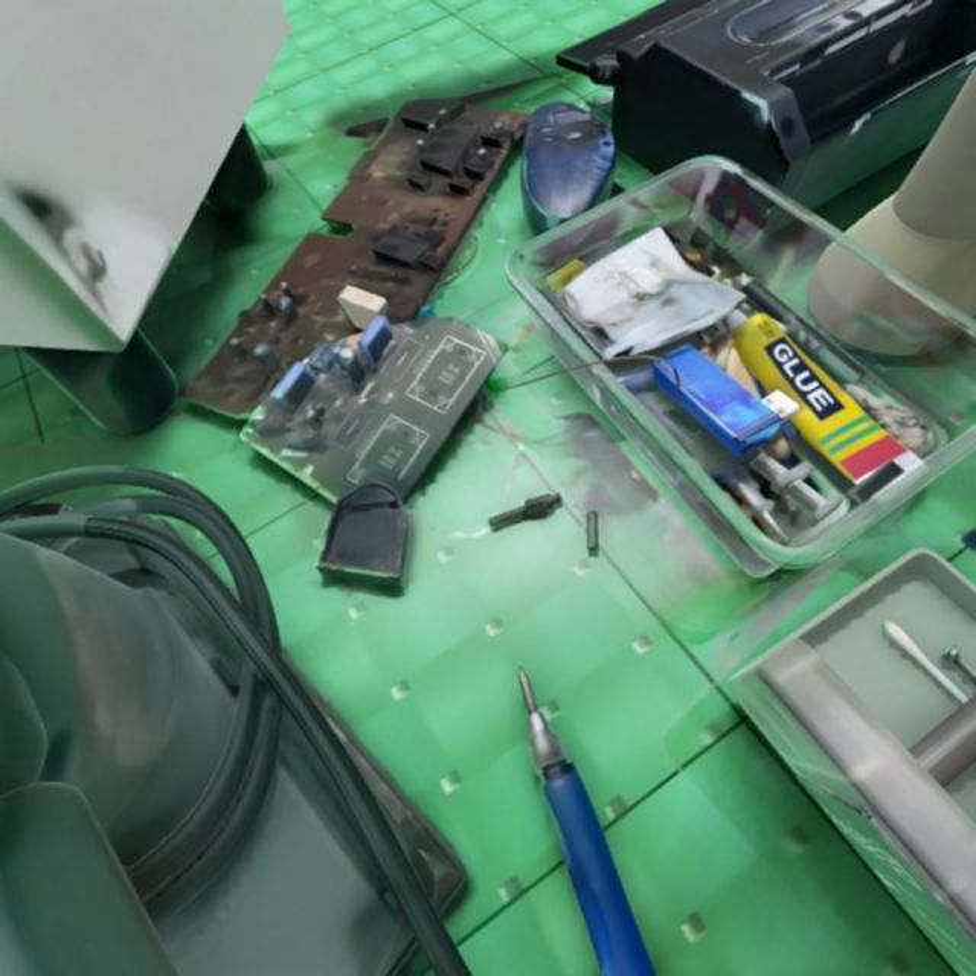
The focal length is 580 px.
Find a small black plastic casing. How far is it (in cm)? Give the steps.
Position in the image: (375, 555)
Opposite edges: (357, 579), (372, 480)
Apparent size = sqrt((372 - 357)**2 + (579 - 480)**2) = 100 px
Actual size ~ 4.2 cm
Depth = focal length * actual size / apparent size = 580 * 4.2 / 100 = 24.4 cm
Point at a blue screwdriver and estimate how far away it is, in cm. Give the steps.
Position in the image: (554, 773)
Opposite edges: (555, 833), (597, 817)
Apparent size = sqrt((597 - 555)**2 + (833 - 817)**2) = 45 px
Actual size ~ 1.4 cm
Depth = focal length * actual size / apparent size = 580 * 1.4 / 45 = 18.0 cm
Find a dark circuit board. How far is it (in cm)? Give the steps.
Position in the image: (397, 371)
Opposite edges: (308, 484), (423, 318)
Apparent size = sqrt((423 - 308)**2 + (484 - 318)**2) = 202 px
Actual size ~ 9.4 cm
Depth = focal length * actual size / apparent size = 580 * 9.4 / 202 = 27.0 cm
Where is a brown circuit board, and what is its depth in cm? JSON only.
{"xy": [359, 275], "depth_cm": 30.7}
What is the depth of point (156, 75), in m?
0.24
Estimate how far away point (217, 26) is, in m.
0.28
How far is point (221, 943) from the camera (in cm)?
12.9
